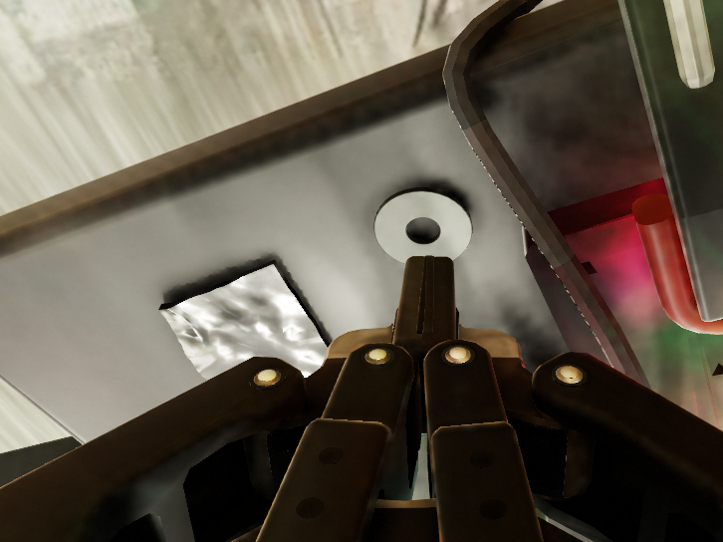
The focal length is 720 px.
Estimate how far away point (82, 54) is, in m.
1.003
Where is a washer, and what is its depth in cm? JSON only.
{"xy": [420, 204], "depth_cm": 17.6}
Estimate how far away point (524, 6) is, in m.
0.169
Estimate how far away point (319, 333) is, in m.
0.204
